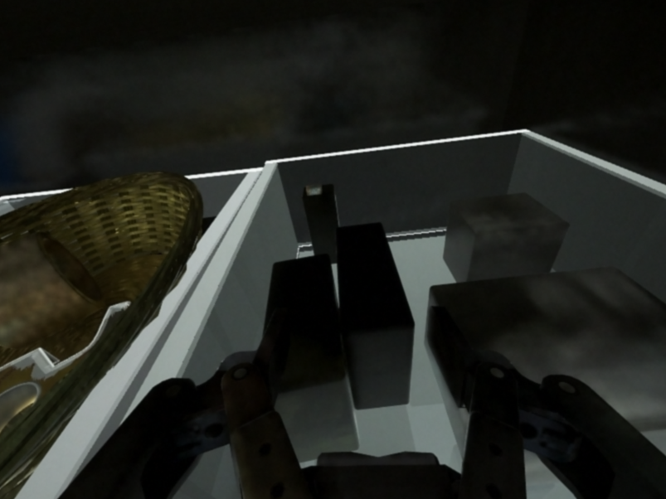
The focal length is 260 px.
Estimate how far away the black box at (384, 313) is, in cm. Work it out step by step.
True size: about 3.9 cm
Edge pixels: (340, 319), (411, 311)
Size in the image = sqrt((411 - 340)^2 + (319 - 311)^2) = 71 px
Distance = focal length * true size / size in the image = 260 * 3.9 / 71 = 14.3 cm
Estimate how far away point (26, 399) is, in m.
0.133
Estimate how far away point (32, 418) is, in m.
0.077
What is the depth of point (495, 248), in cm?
22.5
